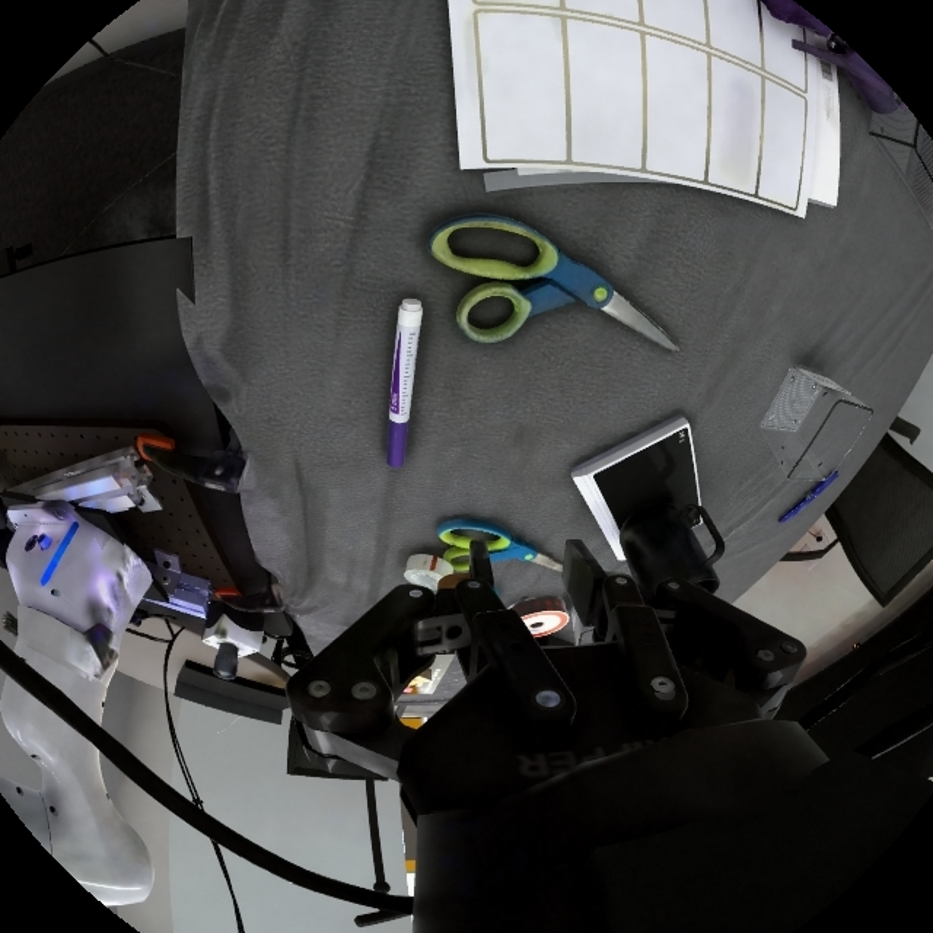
Question: How big is the gap between the gripper tips and point [88, 397]? Report lengths in cm.
Answer: 38.8 centimetres away.

Question: Distance the end effector must still advance to come level with the purple marker @ [404, 350]? Report lengths in cm.
Answer: It's 10.2 centimetres.

Question: The empty clear container @ [799, 423], relative to the gripper: left side or right side?
Answer: Right, I think.

Question: what's the side-to-side gap from the fingers to the purple marker @ [404, 350]
Report lengths in cm.
Answer: From here, 6.4 centimetres to the left.

Question: What distance along the pointing axis separates the jaws from the empty clear container @ [799, 423]? Report lengths in cm.
Answer: 11.7 centimetres more.

Question: to reach point [715, 165] do the jaws go right? Reply YES or NO.
Answer: YES

